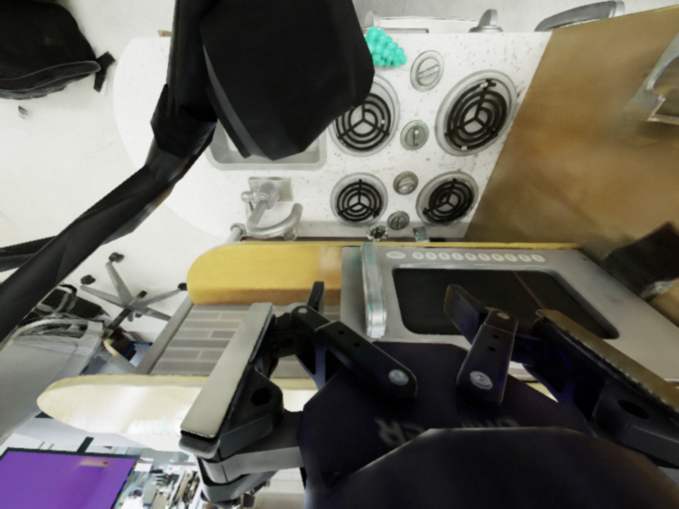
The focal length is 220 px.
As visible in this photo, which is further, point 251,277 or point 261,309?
point 251,277

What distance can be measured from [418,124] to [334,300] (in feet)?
1.181

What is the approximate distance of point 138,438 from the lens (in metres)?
1.244

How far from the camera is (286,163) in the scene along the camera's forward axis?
1.540ft

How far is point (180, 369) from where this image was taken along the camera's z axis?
30.4 centimetres

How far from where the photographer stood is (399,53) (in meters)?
0.337

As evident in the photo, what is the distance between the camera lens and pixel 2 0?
61.2cm

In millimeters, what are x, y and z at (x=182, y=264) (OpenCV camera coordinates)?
(-1029, 67, 1452)

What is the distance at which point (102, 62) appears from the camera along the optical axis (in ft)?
2.617

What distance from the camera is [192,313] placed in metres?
0.376

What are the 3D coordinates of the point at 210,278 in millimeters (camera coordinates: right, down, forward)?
(-201, 38, 346)

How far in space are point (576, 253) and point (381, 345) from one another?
0.349 metres

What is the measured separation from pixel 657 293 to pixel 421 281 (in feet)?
0.734

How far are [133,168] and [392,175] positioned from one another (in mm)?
1263

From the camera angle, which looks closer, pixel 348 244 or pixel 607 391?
pixel 607 391

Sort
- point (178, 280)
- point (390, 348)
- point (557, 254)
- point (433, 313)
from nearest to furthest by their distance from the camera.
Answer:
point (390, 348) < point (433, 313) < point (557, 254) < point (178, 280)

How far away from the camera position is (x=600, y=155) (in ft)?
0.888
